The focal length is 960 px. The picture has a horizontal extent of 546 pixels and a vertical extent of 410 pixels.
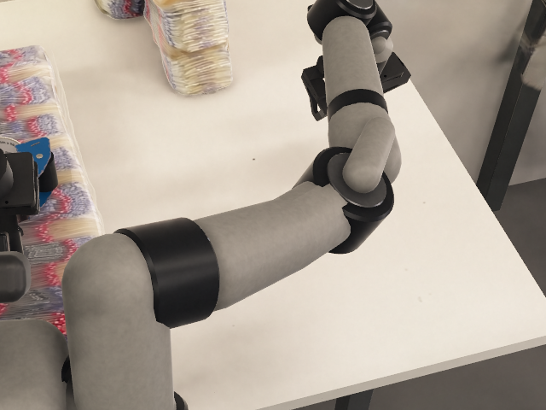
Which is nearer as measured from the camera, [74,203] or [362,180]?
[362,180]

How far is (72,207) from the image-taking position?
1.297 m

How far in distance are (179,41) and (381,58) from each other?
0.446 meters

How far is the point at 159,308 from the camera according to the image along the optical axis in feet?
2.428

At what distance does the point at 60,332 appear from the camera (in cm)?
80.9

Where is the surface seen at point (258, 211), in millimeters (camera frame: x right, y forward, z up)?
(-12, 831, -6)

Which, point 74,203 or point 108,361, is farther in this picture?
point 74,203

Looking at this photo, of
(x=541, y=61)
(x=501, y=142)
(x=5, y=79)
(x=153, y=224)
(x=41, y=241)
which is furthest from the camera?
(x=501, y=142)

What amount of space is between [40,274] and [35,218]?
9.9 centimetres

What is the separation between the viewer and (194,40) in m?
1.526

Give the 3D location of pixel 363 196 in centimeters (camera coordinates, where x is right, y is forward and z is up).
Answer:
(8.4, 89.6, 0.8)

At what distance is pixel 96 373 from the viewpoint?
74.3 cm

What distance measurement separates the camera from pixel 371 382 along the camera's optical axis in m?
1.280

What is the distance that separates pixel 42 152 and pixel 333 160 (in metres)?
0.475

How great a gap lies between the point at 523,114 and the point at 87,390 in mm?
1806

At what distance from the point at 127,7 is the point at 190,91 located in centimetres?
23.7

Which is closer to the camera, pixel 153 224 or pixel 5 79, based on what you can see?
pixel 153 224

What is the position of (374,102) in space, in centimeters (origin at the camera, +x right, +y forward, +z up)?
(10.5, 99.1, 10.6)

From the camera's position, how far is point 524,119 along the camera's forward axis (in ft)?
7.770

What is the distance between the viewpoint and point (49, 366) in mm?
776

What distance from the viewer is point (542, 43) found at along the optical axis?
85.88 inches

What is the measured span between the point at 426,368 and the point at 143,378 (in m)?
0.634

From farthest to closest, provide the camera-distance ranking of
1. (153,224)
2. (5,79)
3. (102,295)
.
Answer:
(5,79) → (153,224) → (102,295)
